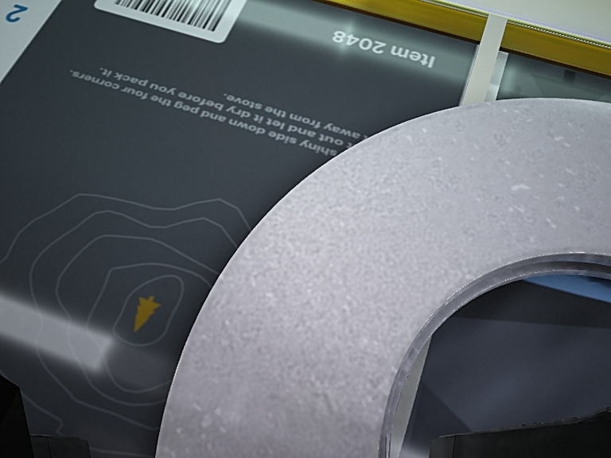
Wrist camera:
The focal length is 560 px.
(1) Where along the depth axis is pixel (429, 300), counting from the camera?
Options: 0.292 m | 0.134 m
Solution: 0.134 m
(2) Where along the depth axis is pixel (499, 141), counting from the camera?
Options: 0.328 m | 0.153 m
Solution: 0.153 m
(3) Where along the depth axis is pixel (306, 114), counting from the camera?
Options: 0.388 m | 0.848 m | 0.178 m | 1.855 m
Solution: 0.178 m
